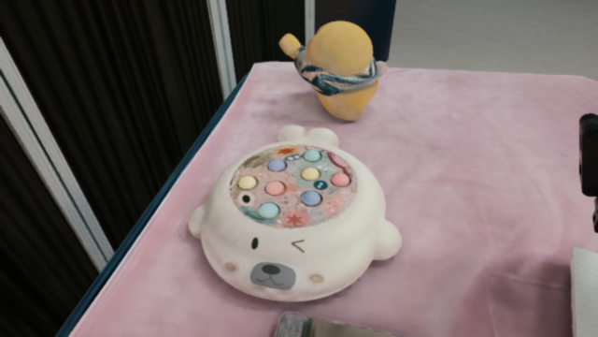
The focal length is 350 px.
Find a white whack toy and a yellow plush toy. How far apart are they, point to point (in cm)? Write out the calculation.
White whack toy: pixel (304, 217), depth ≈ 35.6 cm
Yellow plush toy: pixel (330, 52), depth ≈ 53.7 cm
Gap in the image plane ≈ 23.0 cm
Depth gap = 53.7 − 35.6 = 18.1 cm
Distance = √(gap in the image plane² + depth gap²) = √(23.0² + 18.1²) = 29.3 cm
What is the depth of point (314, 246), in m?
0.335
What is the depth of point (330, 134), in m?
0.494
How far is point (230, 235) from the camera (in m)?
0.354
